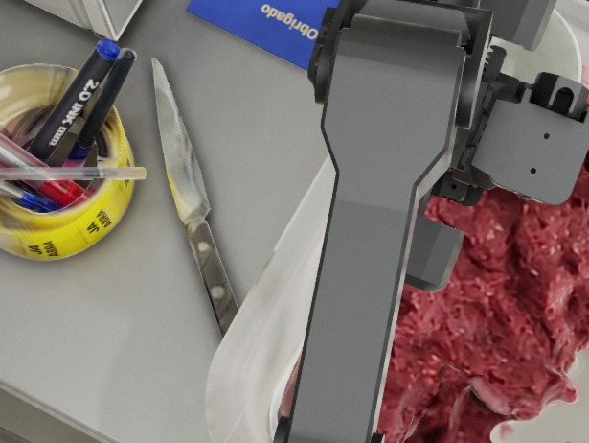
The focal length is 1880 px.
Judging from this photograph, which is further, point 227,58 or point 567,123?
point 227,58

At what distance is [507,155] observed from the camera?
1.014m

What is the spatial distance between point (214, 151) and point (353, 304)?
471 mm

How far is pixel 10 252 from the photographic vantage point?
4.285 feet

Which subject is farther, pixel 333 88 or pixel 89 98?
pixel 89 98

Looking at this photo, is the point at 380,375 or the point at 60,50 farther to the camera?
the point at 60,50

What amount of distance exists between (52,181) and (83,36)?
129mm

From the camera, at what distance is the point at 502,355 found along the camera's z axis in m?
1.254

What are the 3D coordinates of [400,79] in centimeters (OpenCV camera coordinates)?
(5.0, -6.7, 87.5)

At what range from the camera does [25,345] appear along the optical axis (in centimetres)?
128.6

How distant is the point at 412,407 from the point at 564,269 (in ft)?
0.450

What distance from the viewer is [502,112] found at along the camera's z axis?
1.013 m

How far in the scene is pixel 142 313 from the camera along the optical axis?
129.0 centimetres

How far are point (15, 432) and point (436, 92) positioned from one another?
142.8 cm

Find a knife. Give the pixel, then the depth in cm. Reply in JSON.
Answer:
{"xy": [222, 308], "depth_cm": 127.6}

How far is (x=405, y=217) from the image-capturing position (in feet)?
2.871

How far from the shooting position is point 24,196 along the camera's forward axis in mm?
1279

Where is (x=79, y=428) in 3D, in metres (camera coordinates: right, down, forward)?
(-0.148, 0.141, 1.290)
